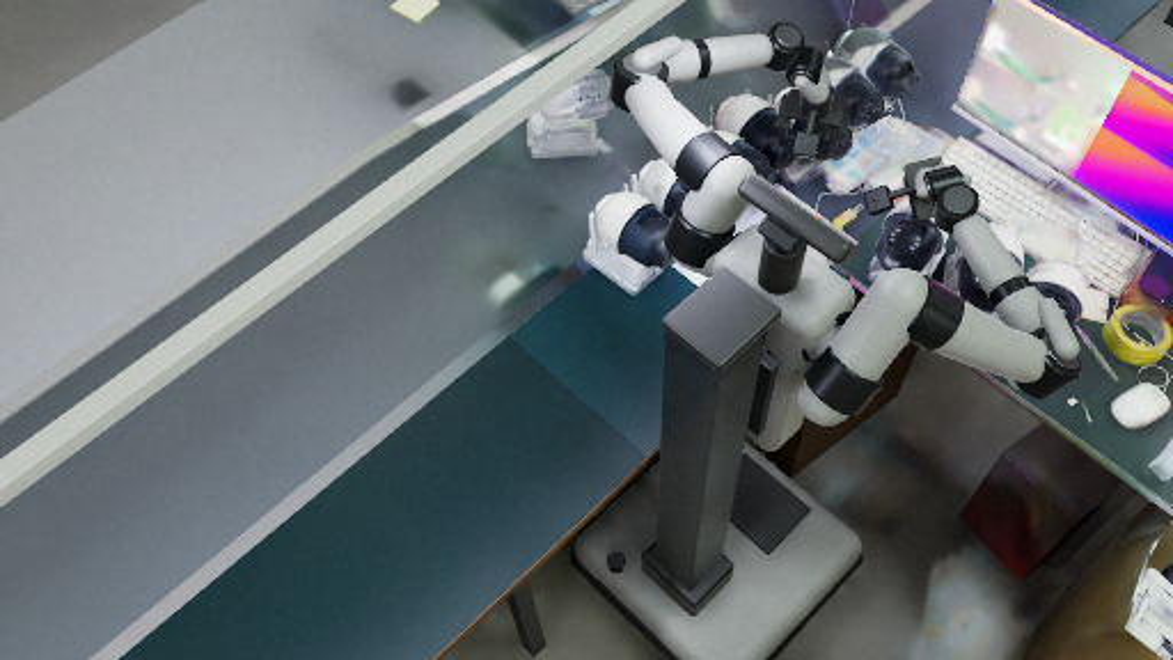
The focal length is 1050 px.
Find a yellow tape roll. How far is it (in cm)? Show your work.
Pixel: (1139, 312)
Endpoints: (1119, 357), (1156, 311)
Size in the image = sqrt((1156 - 1119)**2 + (357 - 311)**2) = 59 px
True size ~ 11.4 cm
Depth = focal length * true size / size in the image = 1050 * 11.4 / 59 = 202.9 cm
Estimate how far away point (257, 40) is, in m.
2.491
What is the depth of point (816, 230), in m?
1.367
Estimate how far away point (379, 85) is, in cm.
239.5
